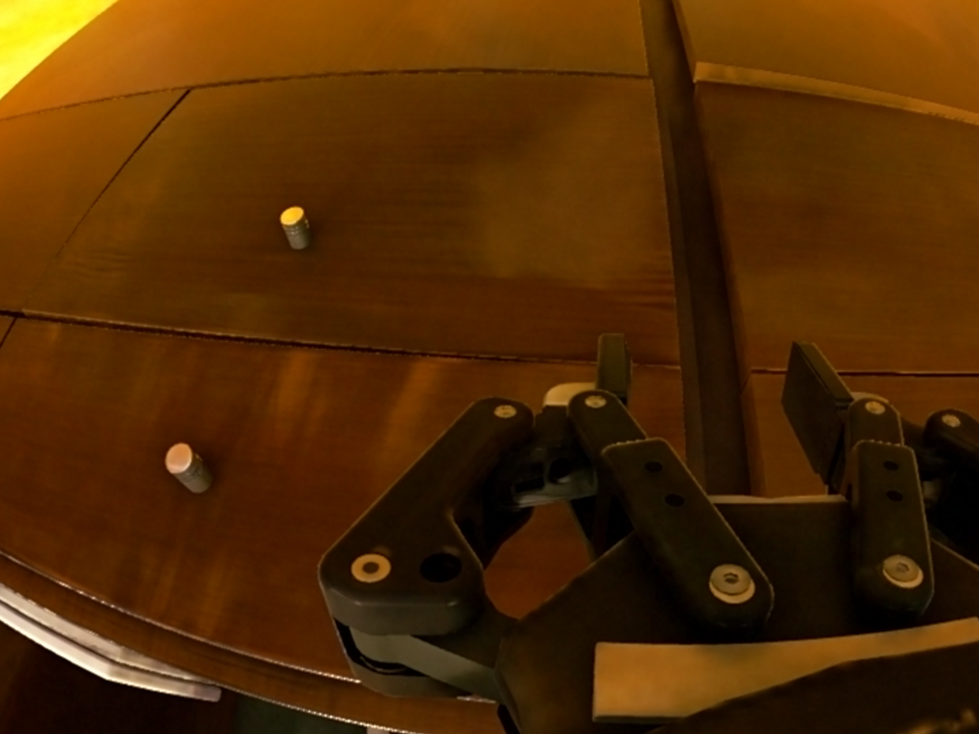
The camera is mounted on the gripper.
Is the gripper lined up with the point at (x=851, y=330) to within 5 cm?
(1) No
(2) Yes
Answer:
(1)
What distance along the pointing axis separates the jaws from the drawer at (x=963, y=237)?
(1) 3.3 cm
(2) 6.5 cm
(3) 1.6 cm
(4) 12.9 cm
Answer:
(4)
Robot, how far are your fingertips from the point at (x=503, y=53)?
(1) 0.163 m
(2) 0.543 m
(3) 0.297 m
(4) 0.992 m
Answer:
(3)
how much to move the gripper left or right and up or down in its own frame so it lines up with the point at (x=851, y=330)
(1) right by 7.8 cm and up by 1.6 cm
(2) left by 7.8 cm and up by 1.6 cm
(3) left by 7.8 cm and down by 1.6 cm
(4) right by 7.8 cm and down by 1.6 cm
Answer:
(4)
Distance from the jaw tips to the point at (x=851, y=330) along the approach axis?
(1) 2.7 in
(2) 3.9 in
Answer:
(1)
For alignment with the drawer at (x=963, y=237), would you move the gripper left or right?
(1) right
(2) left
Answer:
(1)
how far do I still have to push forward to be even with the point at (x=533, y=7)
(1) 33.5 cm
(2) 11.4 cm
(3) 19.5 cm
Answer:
(1)
